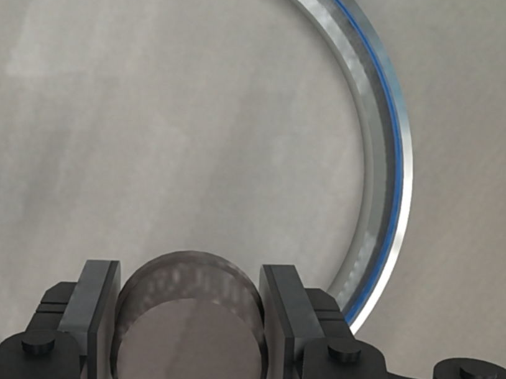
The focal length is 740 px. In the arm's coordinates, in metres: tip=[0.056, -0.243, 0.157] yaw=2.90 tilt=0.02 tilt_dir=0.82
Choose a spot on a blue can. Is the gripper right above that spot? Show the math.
Blue can: at (352, 286)
Going straight down, the gripper lands at: (191, 213)
Error right in the picture ≈ 0.048 m
Error up in the picture ≈ -0.019 m
Picture right, in the arm's axes = (cos(yaw), sin(yaw)) = (cos(2.90), sin(2.90)) = (-0.971, 0.239)
Picture up, in the arm's axes = (-sin(yaw), cos(yaw)) = (-0.239, -0.971)
Move = error right * picture right + error up * picture up = 0.048 * (-0.971, 0.239) + (-0.019) * (-0.239, -0.971) = (-0.042, 0.030) m
Goal = tip + move = (0.056, -0.243) + (-0.042, 0.030) = (0.014, -0.213) m
Distance to move = sqrt((-0.042)^2 + 0.030^2) = 0.052 m
Lined up (within 0.02 m)? 0.052 >= 0.02, so no
